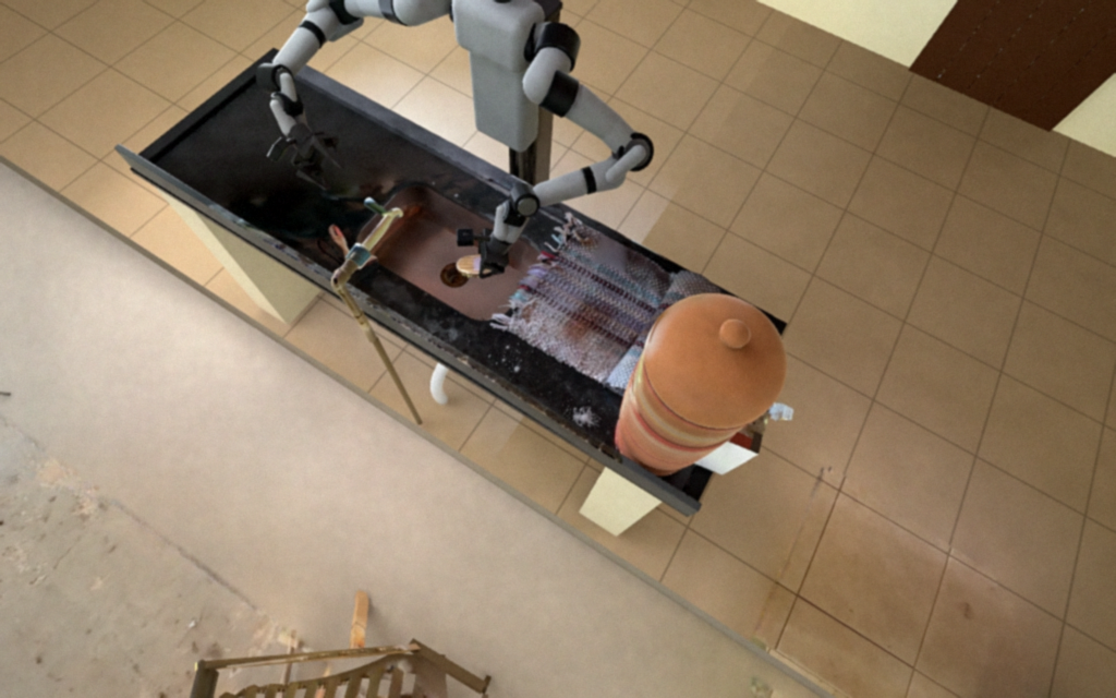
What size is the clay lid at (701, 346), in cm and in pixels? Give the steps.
Actual size ≈ 22.4 cm
Edges: (665, 310), (766, 411)
Apparent size = √((766 − 665)² + (411 − 310)²) = 143 px
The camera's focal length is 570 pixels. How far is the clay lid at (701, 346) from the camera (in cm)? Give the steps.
Depth = focal length × actual size ÷ apparent size = 570 × 22.4 ÷ 143 = 89.3 cm
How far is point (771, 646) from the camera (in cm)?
195.3
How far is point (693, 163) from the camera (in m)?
2.83
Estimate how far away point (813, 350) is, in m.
2.43
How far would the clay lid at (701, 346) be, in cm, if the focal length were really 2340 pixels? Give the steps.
Depth = focal length × actual size ÷ apparent size = 2340 × 22.4 ÷ 143 = 366.5 cm
